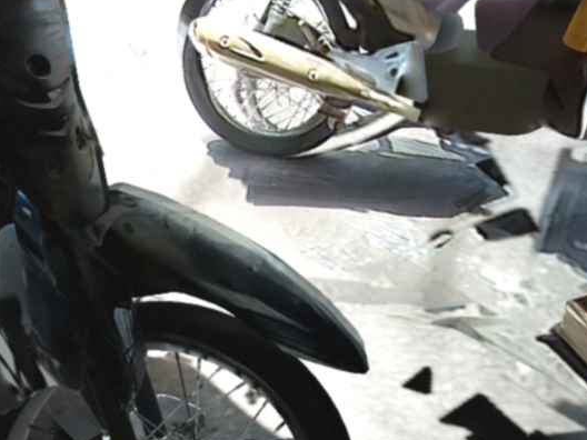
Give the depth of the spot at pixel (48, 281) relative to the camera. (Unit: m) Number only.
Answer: 1.098
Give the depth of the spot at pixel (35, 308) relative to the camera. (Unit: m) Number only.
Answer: 1.096
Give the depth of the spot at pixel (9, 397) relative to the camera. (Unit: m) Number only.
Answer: 1.161
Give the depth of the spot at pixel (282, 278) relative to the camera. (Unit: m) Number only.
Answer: 1.090
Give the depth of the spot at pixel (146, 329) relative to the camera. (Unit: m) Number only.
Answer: 1.139
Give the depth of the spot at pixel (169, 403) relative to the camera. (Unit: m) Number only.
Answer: 1.693
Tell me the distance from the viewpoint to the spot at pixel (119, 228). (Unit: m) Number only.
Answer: 1.049
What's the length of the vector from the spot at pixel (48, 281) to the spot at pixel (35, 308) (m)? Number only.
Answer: 0.036
